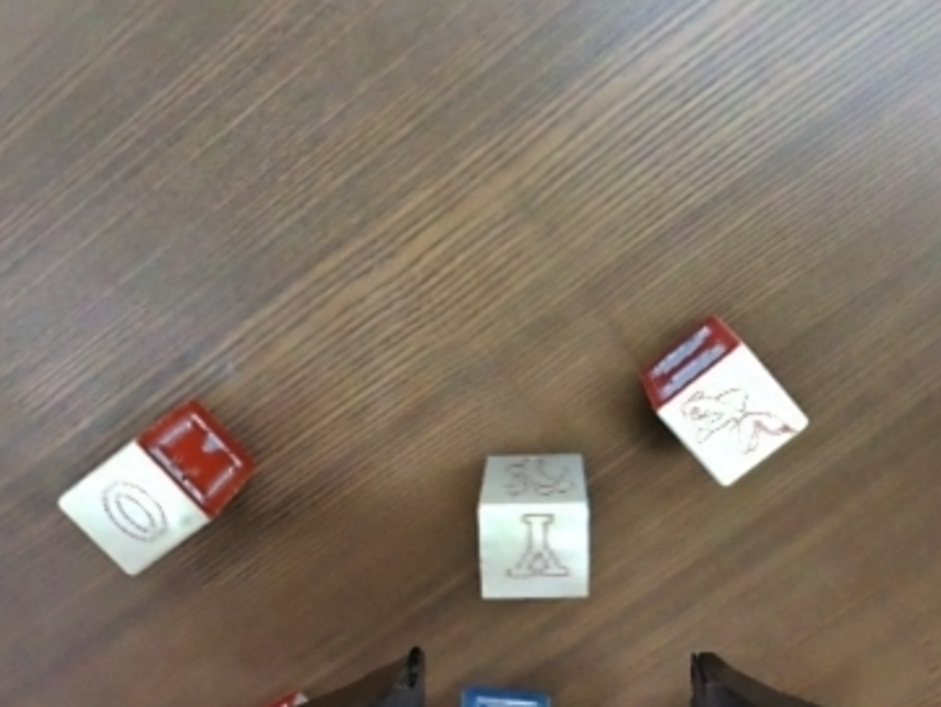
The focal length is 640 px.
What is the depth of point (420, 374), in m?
0.20
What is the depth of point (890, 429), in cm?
20.3
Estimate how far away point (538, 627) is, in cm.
21.9
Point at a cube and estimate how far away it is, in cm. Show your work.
Pixel: (551, 517)
Opposite edges: (480, 525), (589, 525)
Size in the image = 589 - 480 = 109 px
True size ≈ 3.0 cm
Depth = focal length × true size / size in the image = 640 × 3.0 / 109 = 17.6 cm
